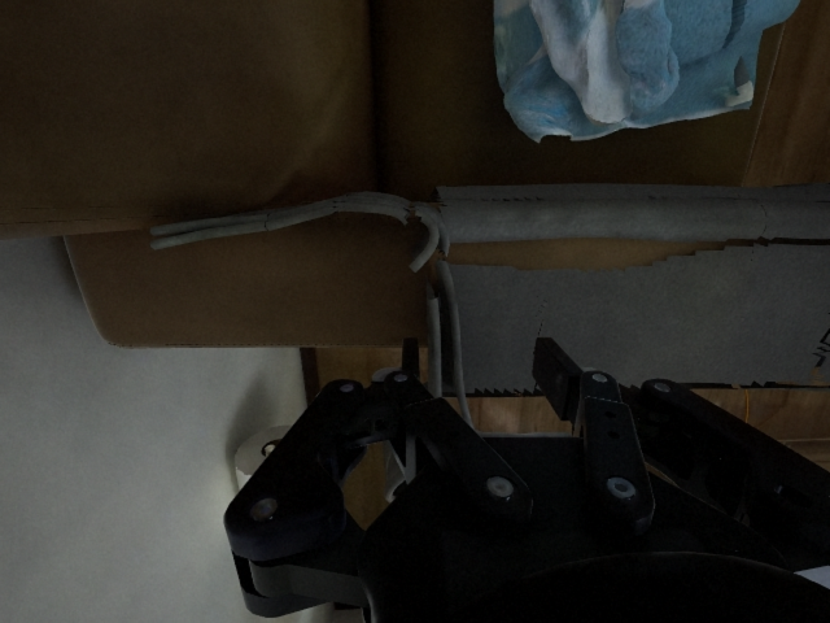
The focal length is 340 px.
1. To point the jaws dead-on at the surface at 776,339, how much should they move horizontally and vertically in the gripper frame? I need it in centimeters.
23.4 centimeters right, 2.6 centimeters down
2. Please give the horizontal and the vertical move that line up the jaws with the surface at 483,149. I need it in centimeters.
5.9 centimeters right, 12.5 centimeters up
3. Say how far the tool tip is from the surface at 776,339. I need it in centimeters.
~24.6 centimeters
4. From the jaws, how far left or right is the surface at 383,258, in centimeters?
5.1 centimeters left
